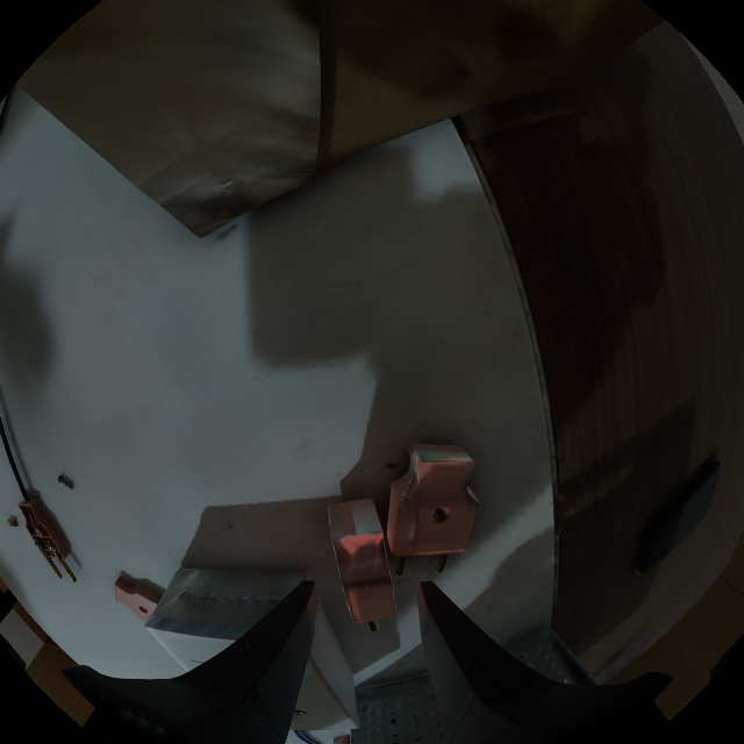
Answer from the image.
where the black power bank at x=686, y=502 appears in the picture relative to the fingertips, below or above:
above
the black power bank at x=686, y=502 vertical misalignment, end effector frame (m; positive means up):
-0.047
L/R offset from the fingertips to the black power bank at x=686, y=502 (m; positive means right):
0.277
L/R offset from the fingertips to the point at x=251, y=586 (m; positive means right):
-0.050
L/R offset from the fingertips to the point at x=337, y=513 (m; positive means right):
-0.011
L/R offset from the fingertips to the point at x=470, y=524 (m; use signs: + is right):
0.039
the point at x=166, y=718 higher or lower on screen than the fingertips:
lower
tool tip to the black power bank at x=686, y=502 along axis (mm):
70
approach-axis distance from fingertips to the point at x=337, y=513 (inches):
0.7
